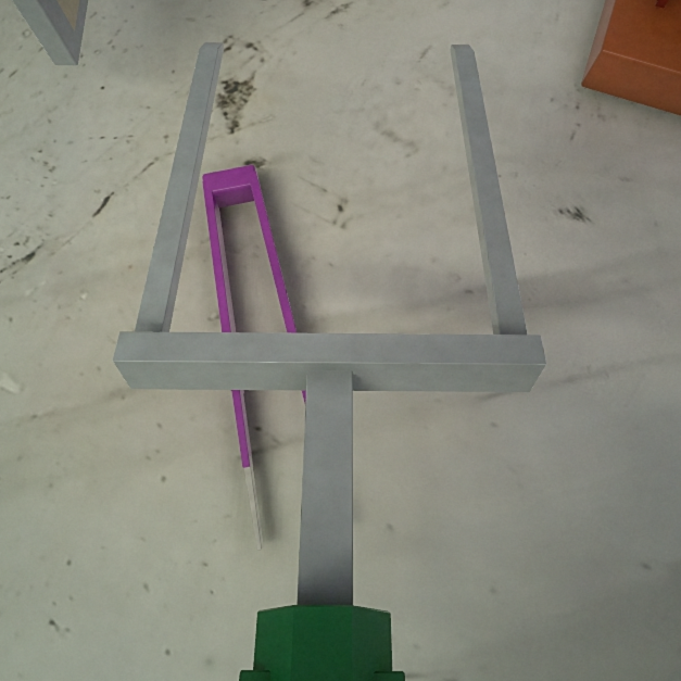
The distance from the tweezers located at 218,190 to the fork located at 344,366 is 5.6in.
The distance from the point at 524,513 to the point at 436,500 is 1.3in.
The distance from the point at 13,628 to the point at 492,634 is 6.5in.
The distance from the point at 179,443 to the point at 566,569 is 5.8in.
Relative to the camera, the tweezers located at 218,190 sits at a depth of 9.2in.
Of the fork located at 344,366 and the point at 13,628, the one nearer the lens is the fork located at 344,366.
